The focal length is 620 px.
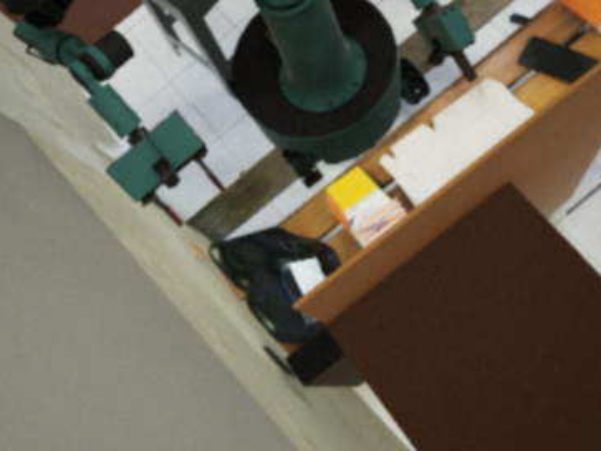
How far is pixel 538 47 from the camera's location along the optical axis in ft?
4.64

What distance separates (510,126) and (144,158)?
82.1 centimetres

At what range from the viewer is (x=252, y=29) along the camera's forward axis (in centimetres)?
182.7

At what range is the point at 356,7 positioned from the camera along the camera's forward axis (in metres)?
1.76

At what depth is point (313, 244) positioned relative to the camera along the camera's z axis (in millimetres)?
1380

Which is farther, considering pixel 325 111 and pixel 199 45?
pixel 199 45

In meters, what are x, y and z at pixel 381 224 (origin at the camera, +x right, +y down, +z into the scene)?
(0.159, -0.002, 1.211)

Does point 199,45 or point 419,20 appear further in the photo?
point 199,45

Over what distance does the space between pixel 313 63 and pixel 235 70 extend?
357 mm

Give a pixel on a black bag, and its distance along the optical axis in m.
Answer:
(269, 292), 1.297 m

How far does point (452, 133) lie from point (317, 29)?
39.4cm

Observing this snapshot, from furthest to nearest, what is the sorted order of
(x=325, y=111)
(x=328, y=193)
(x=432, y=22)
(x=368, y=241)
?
(x=325, y=111) → (x=328, y=193) → (x=368, y=241) → (x=432, y=22)

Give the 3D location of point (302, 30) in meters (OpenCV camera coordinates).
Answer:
(0.004, -0.445, 1.399)

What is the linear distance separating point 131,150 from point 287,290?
469mm

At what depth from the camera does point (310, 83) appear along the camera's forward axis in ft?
5.34

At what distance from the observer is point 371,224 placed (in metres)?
1.21

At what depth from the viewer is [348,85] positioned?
1.68m

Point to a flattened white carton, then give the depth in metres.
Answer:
(426, 184), 1.392 metres

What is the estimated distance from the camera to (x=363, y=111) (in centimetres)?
167.8
